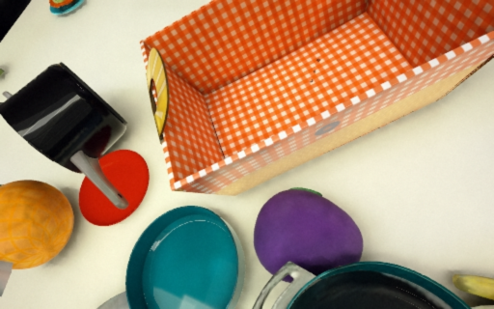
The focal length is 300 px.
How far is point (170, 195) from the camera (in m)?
0.338
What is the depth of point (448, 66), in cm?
20.5
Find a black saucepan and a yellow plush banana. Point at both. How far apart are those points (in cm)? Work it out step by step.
Black saucepan: at (48, 108), depth ≈ 31.4 cm
Yellow plush banana: at (482, 290), depth ≈ 19.8 cm
Offset in the image plane ≈ 38.3 cm
Depth offset = 31.4 - 19.8 = 11.6 cm
Straight-line distance = sqrt(offset in the image plane^2 + depth offset^2) = sqrt(38.3^2 + 11.6^2) = 40.0 cm
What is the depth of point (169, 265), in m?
0.301
